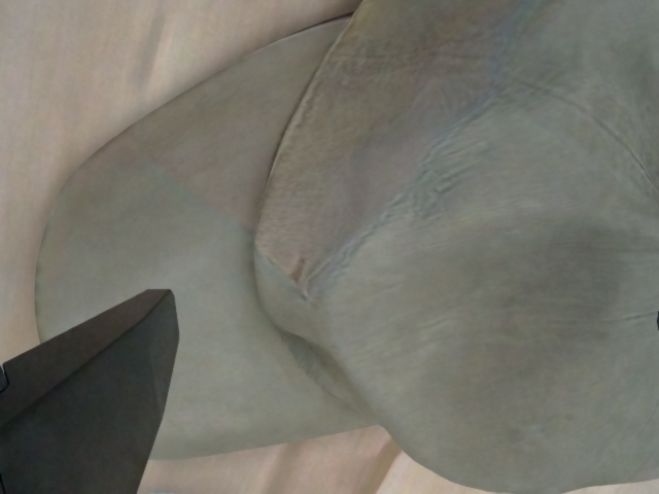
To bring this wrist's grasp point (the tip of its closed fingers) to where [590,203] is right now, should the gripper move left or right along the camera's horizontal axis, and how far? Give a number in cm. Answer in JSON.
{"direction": "right", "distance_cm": 4.5}

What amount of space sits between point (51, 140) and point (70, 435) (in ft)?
0.568

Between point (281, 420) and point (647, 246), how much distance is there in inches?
5.40

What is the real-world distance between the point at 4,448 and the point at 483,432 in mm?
150

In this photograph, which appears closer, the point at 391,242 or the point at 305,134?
the point at 391,242

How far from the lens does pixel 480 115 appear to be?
0.143 metres

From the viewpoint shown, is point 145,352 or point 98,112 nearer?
point 145,352

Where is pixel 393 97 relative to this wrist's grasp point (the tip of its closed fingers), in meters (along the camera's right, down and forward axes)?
(0.002, -0.048, 0.052)

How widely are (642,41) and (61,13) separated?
16.8 cm

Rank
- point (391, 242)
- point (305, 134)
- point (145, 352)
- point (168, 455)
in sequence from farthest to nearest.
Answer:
1. point (168, 455)
2. point (305, 134)
3. point (391, 242)
4. point (145, 352)

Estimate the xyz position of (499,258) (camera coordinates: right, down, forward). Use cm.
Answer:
(4.5, 0.3, 17.0)

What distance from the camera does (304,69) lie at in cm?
19.3

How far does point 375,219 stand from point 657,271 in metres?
0.069

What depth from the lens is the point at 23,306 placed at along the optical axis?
25.0cm

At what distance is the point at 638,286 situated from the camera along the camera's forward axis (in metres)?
0.158

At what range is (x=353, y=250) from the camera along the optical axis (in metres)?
0.166

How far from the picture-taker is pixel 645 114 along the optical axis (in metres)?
0.152

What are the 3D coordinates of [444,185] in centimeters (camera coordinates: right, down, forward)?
(2.7, -1.4, 15.1)

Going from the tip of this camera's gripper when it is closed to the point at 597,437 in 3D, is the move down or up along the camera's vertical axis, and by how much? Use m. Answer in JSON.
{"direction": "down", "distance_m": 0.043}

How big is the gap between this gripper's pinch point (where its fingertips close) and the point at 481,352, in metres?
0.082

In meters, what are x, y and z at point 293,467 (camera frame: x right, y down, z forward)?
(-0.015, 0.095, 0.280)

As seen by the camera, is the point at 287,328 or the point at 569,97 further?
the point at 287,328

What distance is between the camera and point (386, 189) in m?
0.158

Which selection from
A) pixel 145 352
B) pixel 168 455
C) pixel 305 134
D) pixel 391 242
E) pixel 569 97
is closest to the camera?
pixel 145 352

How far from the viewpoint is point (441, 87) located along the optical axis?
0.149 metres

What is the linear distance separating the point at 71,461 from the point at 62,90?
171 mm

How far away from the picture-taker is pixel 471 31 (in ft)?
0.485
